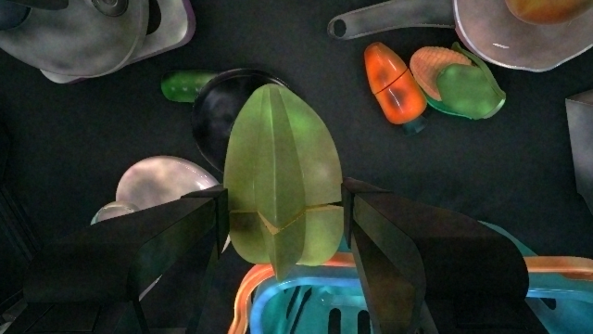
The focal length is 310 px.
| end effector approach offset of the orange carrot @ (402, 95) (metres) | 0.125 |
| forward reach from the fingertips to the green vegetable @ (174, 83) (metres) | 0.175 |
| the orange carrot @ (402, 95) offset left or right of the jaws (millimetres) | 87 to the right |
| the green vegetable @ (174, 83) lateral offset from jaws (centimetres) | 10.9 to the left |
